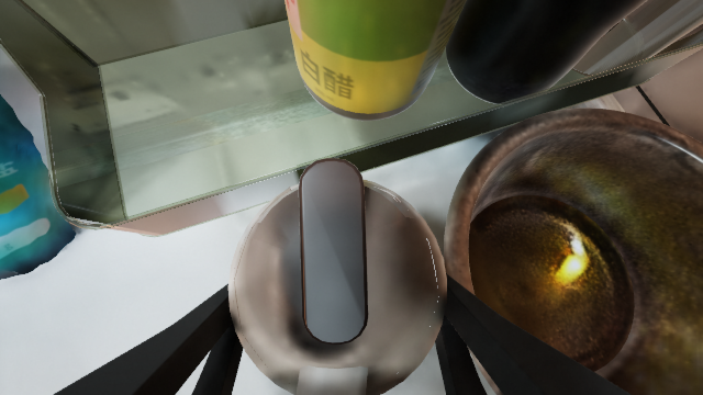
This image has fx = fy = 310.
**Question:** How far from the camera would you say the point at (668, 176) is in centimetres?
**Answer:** Around 20.6 cm

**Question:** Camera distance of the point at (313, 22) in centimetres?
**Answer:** Around 12.5 cm

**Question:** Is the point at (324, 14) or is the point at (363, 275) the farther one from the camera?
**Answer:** The point at (324, 14)

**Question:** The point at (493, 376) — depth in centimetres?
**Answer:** Around 6.6 cm

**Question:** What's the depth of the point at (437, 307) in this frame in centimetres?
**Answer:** Around 8.5 cm

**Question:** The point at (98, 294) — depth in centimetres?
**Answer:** Around 24.4 cm

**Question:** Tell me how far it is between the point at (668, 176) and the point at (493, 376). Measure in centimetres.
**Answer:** Around 23.4 cm

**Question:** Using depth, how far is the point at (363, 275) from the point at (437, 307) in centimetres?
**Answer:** Around 2.7 cm

